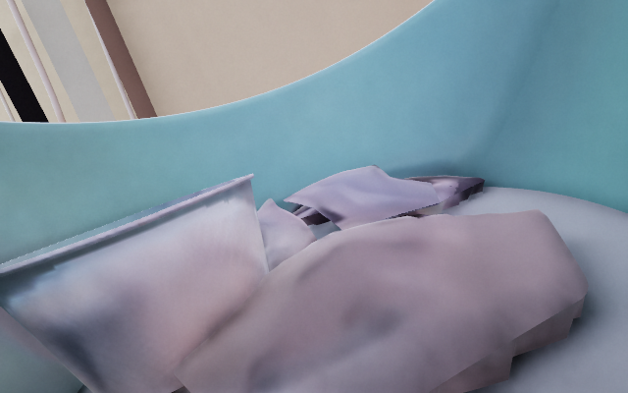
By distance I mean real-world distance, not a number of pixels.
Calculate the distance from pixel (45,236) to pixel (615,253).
25.6 cm
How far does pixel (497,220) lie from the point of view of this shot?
9.8 cm
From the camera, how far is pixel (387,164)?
25.4 cm
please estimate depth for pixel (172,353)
9.1 cm
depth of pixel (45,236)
13.8 cm
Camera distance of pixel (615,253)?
8.9 cm
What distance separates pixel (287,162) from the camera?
27.8 cm
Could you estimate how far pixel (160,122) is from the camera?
23.0 cm
